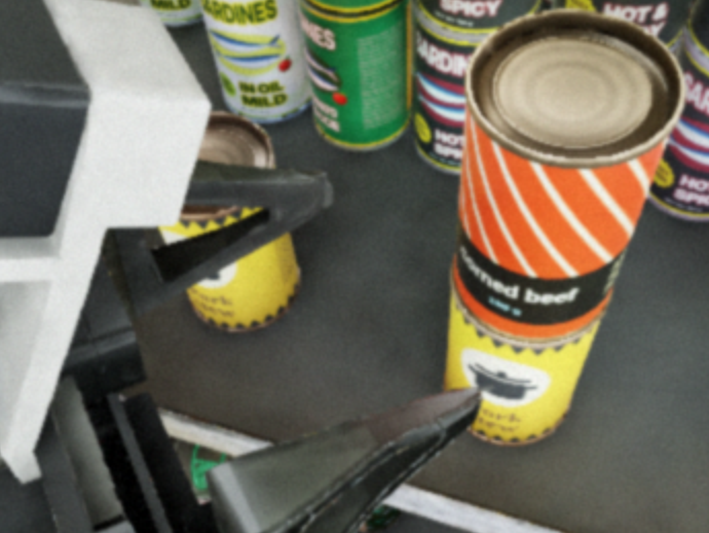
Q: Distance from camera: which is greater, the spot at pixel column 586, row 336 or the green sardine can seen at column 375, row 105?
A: the green sardine can seen at column 375, row 105
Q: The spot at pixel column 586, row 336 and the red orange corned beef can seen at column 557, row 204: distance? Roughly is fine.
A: 8 centimetres
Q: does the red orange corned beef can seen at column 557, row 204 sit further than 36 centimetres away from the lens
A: no
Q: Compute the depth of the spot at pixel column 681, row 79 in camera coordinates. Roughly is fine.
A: 21 centimetres
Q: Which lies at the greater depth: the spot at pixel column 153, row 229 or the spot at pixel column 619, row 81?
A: the spot at pixel column 153, row 229
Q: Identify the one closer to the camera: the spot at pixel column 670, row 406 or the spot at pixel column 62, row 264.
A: the spot at pixel column 62, row 264
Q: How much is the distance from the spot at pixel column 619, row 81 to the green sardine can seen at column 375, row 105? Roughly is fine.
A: 21 centimetres
